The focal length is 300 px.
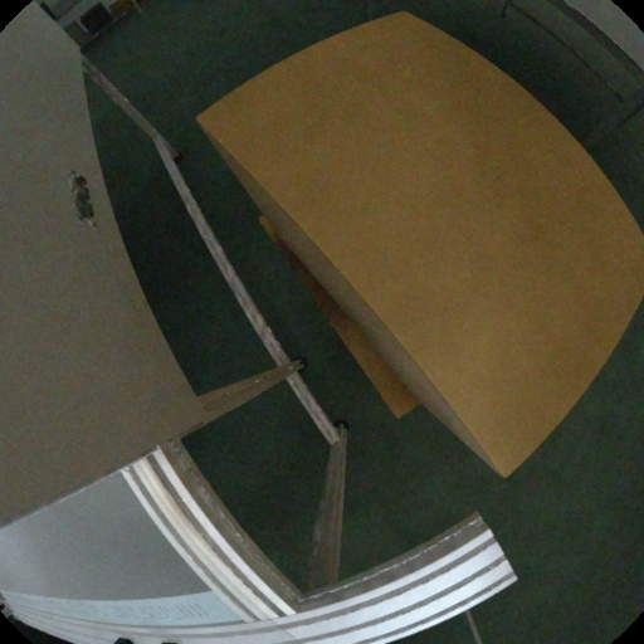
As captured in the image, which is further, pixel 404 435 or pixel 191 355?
pixel 191 355

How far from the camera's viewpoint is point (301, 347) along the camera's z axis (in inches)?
38.07

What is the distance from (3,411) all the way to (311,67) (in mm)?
337

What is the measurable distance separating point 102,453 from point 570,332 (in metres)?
0.33

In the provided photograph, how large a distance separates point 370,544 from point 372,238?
1151 millimetres

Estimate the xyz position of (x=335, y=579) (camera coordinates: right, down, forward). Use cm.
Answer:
(1.6, 30.4, 26.0)

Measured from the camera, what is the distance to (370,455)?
92.4 centimetres

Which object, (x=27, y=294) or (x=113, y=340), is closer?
(x=27, y=294)

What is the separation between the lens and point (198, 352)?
1001mm

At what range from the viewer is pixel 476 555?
0.528ft

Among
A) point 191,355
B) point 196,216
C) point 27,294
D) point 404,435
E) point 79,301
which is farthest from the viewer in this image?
point 191,355

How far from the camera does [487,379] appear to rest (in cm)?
17.7

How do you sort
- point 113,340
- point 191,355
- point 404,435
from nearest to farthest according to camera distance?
1. point 113,340
2. point 404,435
3. point 191,355

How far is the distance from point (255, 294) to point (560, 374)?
36.35 inches

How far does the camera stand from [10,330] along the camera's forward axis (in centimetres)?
10.3

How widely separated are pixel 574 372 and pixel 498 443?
83mm

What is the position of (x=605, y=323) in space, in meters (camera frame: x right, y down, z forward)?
(0.235, 0.002, 0.168)

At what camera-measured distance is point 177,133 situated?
1.08m

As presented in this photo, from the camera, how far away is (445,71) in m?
0.19

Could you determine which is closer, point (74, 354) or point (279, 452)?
point (74, 354)

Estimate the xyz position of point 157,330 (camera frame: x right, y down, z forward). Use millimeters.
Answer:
(-167, 8, 273)

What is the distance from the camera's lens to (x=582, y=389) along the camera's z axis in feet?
0.55

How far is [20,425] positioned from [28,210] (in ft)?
0.58
